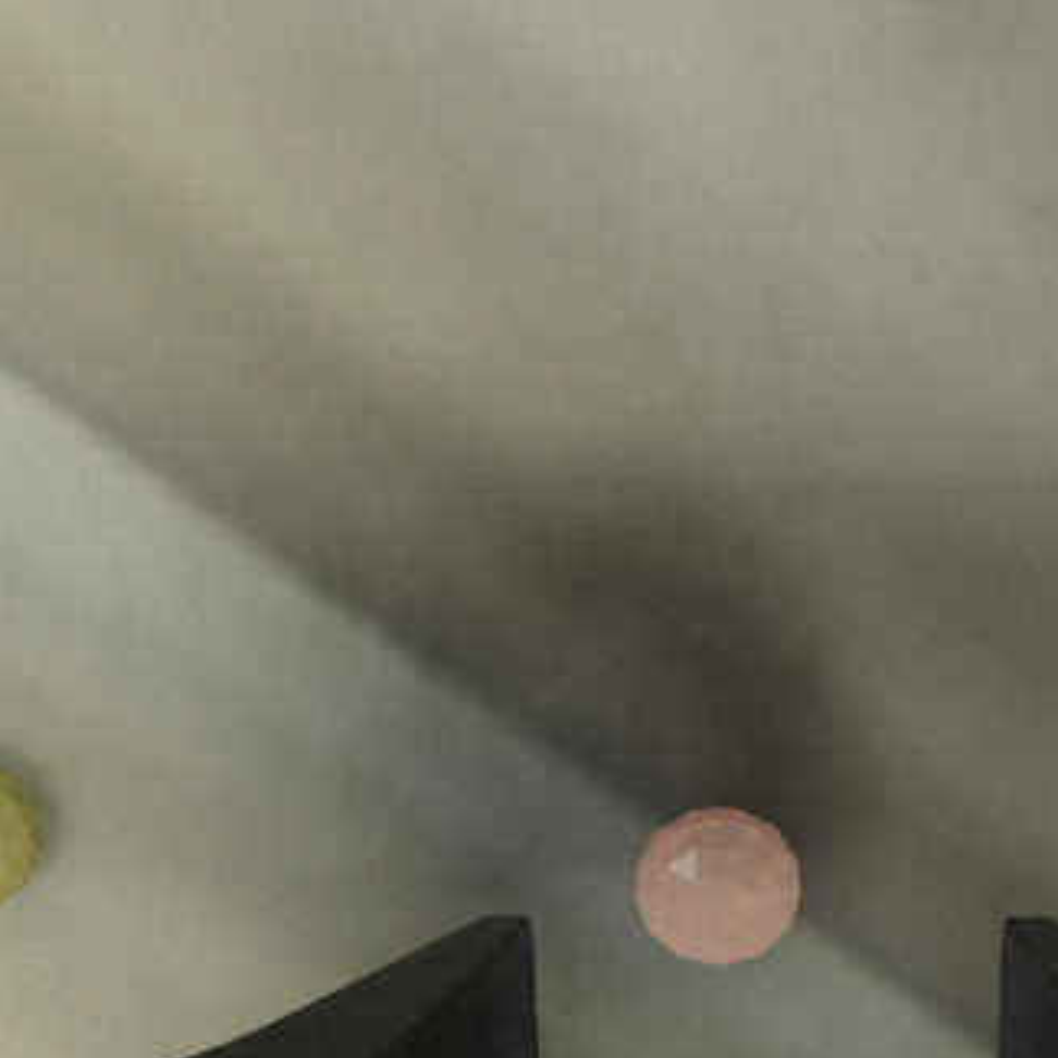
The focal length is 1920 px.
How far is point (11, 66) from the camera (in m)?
0.115
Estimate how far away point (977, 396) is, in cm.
12.1
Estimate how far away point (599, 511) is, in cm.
12.4
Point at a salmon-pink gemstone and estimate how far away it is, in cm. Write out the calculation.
Pixel: (706, 915)
Opposite edges: (636, 886), (799, 886)
Span in pixels = 799 - 636 = 163 px
Real span: about 1.1 cm
Distance = focal length * real span / span in pixels = 1920 * 1.1 / 163 = 13.0 cm
